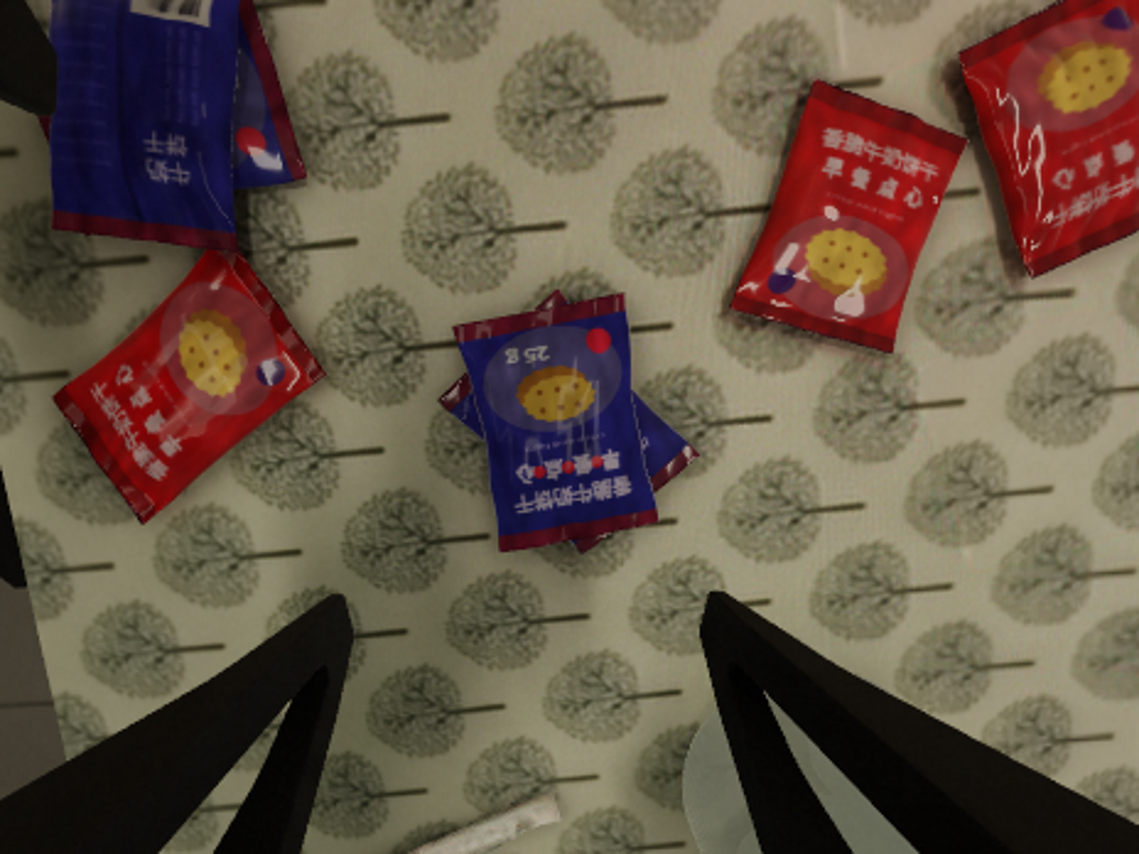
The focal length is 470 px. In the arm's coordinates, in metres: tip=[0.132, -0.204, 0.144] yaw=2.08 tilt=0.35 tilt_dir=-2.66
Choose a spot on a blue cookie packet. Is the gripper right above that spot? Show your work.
Blue cookie packet: at (583, 484)
Spot straight below the gripper: (521, 515)
Gap right in the image ≈ 0.026 m
Gap up in the image ≈ 0.014 m
Image right, in the arm's axes = (cos(yaw), sin(yaw)) = (cos(2.08), sin(2.08)) = (-0.487, 0.873)
Image up, in the arm's axes = (-sin(yaw), cos(yaw)) = (-0.873, -0.487)
Move = gap right × image right + gap up × image up = 0.026 × (-0.487, 0.873) + 0.014 × (-0.873, -0.487) = (-0.025, 0.016) m
Goal = tip + move = (0.132, -0.204) + (-0.025, 0.016) = (0.107, -0.188) m
Distance to move = √((-0.025)² + 0.016²) = 0.030 m
Lined up (within 0.02 m)? 0.030 ≥ 0.02, so no
